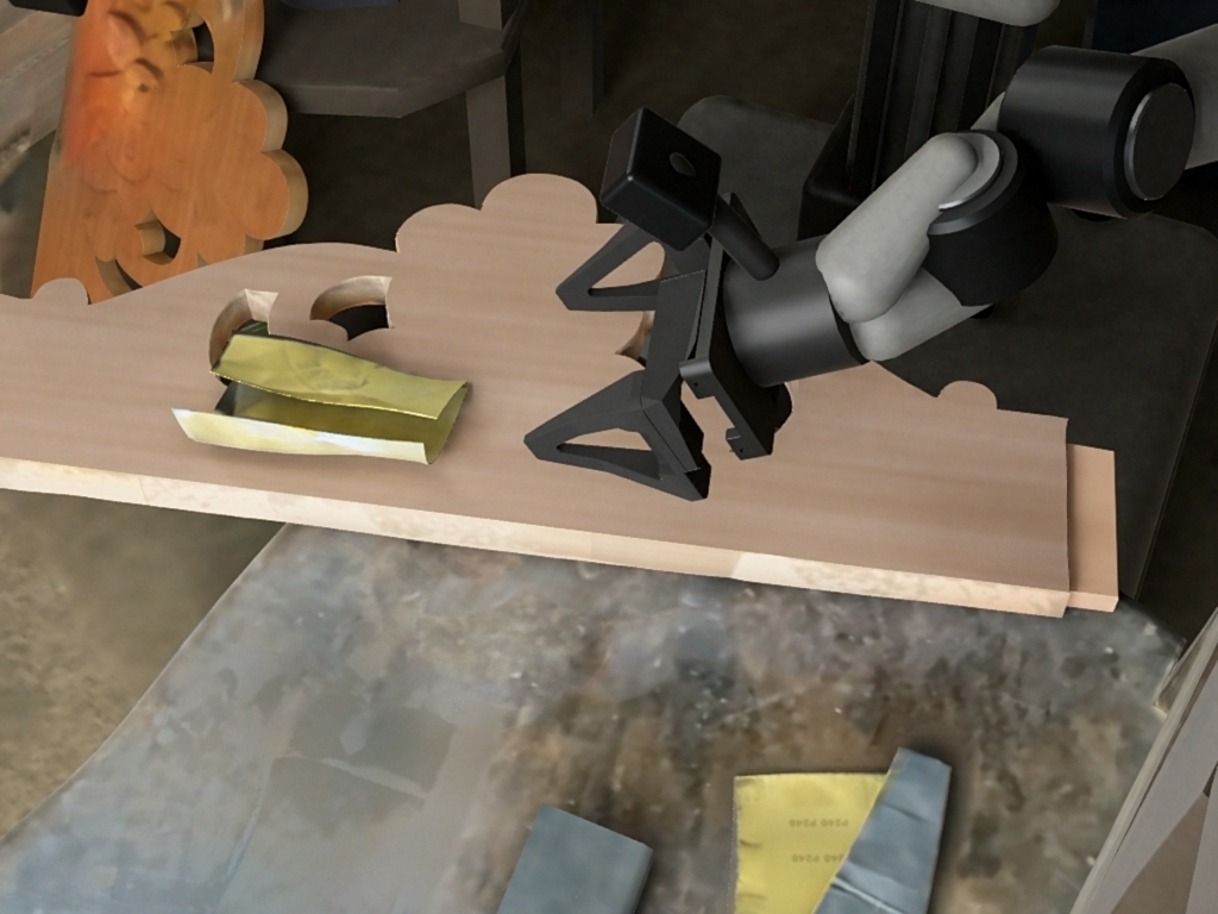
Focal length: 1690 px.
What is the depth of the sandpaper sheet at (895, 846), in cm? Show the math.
Actual size ≈ 3.5 cm
Edge pixels: (861, 828), (936, 868)
Apparent size = √((936 − 861)² + (868 − 828)²) = 85 px
Distance = focal length × actual size ÷ apparent size = 1690 × 3.5 ÷ 85 = 69.6 cm
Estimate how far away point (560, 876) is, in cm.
68.6
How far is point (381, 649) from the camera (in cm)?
77.7
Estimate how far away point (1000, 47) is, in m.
1.110
